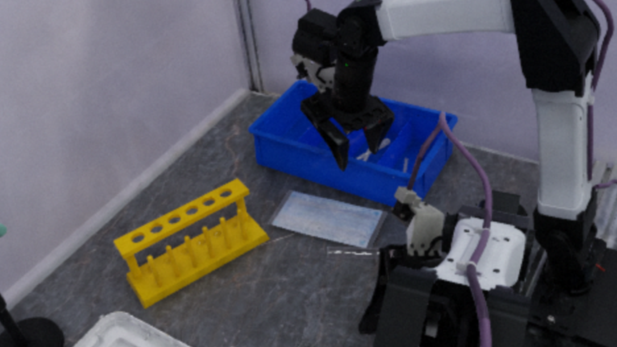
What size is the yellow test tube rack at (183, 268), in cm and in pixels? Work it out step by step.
Real size: about 22.8 cm
Opposite edges: (126, 276), (249, 213)
Size in pixels = sqrt((249 - 126)^2 + (276 - 213)^2) = 138 px
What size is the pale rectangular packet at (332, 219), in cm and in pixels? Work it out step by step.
Real size: about 19.0 cm
Opposite edges: (276, 207), (379, 230)
Size in pixels = sqrt((379 - 276)^2 + (230 - 207)^2) = 106 px
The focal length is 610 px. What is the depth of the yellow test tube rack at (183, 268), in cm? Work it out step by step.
Depth = focal length * real size / size in pixels = 610 * 22.8 / 138 = 100.8 cm
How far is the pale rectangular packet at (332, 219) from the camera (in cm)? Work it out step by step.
Depth = focal length * real size / size in pixels = 610 * 19.0 / 106 = 109.3 cm
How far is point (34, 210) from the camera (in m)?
1.050
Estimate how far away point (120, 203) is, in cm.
118.2
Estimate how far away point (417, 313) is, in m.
0.406
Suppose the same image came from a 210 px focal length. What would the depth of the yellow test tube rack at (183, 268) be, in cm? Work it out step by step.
Depth = focal length * real size / size in pixels = 210 * 22.8 / 138 = 34.7 cm
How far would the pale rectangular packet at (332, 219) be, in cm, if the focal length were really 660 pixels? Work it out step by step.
Depth = focal length * real size / size in pixels = 660 * 19.0 / 106 = 118.3 cm
